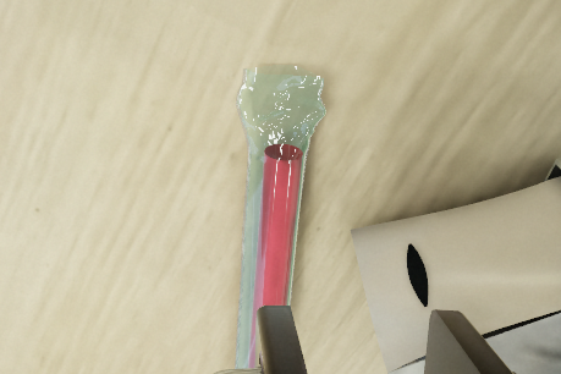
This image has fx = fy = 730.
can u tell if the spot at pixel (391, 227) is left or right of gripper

right

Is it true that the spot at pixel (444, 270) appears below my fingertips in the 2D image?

no

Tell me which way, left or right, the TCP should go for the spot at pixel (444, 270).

right

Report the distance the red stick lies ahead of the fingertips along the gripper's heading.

5.9 cm

